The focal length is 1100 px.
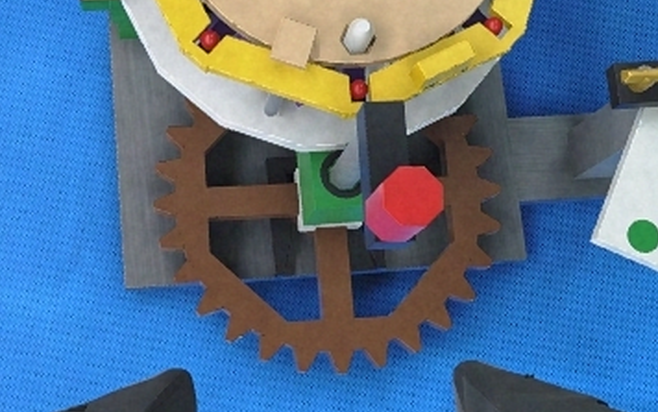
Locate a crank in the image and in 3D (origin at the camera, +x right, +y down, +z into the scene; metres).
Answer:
(405, 193), at (0.020, -0.003, 0.289)

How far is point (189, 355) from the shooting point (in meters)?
0.436

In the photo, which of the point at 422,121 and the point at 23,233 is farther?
the point at 23,233

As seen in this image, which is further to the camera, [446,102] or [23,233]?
[23,233]

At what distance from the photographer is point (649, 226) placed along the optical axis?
363mm

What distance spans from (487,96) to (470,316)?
0.092m

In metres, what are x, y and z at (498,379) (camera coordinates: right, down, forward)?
(0.023, 0.024, 0.152)

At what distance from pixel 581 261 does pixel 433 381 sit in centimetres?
8.1

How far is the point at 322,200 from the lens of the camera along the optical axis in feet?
1.275

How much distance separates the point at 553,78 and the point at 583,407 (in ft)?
1.197

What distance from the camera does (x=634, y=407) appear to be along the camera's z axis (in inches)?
18.07

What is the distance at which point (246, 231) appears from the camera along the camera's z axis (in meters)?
0.441

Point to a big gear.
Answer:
[448,276]

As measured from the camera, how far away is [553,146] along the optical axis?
46.7 centimetres

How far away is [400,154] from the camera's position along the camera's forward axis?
31.8 centimetres

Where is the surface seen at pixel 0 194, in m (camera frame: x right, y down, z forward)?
(-0.134, -0.004, 0.437)

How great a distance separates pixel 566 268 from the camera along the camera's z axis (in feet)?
1.530
